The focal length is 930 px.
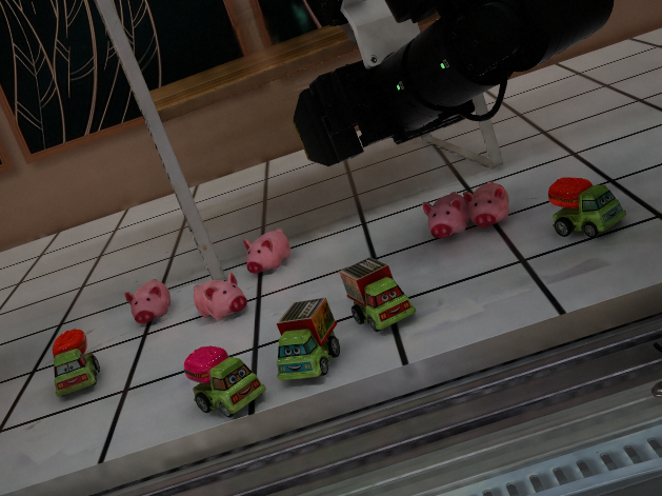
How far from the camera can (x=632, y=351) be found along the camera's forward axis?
50.1 centimetres

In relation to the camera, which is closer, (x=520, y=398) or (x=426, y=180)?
(x=520, y=398)

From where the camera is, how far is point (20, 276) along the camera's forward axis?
1.089 metres

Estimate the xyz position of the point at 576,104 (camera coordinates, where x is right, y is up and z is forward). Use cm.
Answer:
(26.2, 15.3, 99.1)

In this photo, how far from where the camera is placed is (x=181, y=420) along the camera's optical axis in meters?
0.596

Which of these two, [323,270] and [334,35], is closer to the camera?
[323,270]

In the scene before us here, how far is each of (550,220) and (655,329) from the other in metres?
0.205

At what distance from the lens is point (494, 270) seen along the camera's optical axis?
65.7cm

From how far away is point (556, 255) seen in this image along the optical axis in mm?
646

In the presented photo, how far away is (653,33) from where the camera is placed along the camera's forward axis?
46.85 inches

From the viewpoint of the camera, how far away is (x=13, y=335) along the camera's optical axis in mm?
883

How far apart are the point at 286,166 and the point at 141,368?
51.0 centimetres

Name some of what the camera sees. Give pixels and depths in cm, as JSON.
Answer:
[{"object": "green toy truck", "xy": [306, 328], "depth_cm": 59.1}, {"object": "pink pig toy", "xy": [207, 303], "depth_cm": 73.7}]

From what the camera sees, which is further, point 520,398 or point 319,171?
point 319,171

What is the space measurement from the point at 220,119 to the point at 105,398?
2.024ft

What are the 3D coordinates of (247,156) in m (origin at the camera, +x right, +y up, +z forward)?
(-0.111, 0.123, 1.237)

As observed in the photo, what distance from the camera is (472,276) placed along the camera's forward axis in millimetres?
659

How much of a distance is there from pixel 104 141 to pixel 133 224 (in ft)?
0.473
